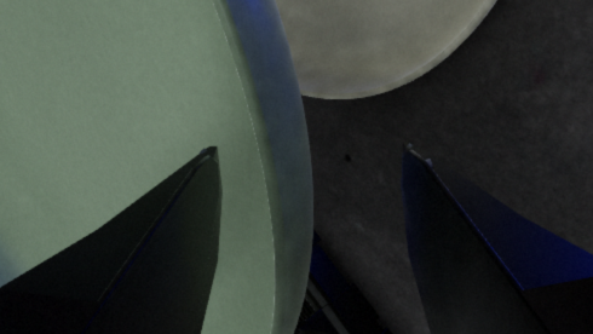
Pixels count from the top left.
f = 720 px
To get my fingers lined up with the spot at (x=357, y=219), which way and how far do I move sideways?
Answer:
24 millimetres right.
Left/right offset of the spot at (x=345, y=69) with respect to the end effector?
Answer:
15 millimetres right.
